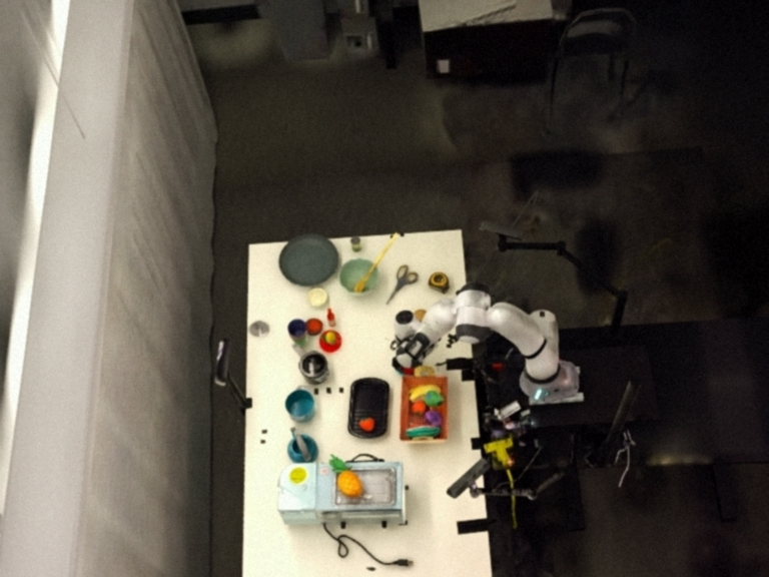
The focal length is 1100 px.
What's the z-distance of the light blue toaster oven @ (315, 486) from the camera? (Unit: meters) No need to be exact.
Answer:
Around 4.0 meters
So how far is the light blue toaster oven @ (315, 486) from the black tray @ (364, 394)? (Unit: meters) No need to be exact.
Answer:
Around 0.5 meters
0.45 meters of clearance, enough for the dark grey plate @ (309, 253)? Return a boolean.
Answer:
True
